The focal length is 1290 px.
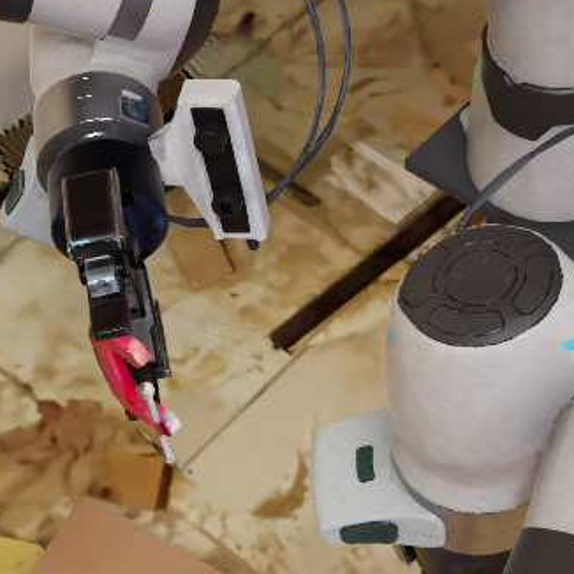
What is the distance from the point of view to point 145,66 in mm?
883

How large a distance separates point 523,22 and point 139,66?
26.7cm

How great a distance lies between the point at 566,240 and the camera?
40.30 inches

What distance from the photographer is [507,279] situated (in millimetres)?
543

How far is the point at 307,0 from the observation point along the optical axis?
2.995ft

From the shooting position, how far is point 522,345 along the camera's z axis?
1.735 feet

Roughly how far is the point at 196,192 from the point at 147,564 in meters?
0.73

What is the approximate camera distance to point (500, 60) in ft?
3.15

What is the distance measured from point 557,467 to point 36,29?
0.54m

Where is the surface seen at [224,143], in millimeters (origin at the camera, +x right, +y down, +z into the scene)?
(-39, -90, 825)

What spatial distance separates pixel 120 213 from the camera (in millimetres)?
748

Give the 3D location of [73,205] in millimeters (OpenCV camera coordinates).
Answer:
(-123, -47, 752)

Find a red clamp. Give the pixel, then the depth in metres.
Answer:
[104, 353], 0.753 metres

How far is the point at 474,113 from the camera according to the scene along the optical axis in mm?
1062

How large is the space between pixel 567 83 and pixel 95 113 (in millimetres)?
342
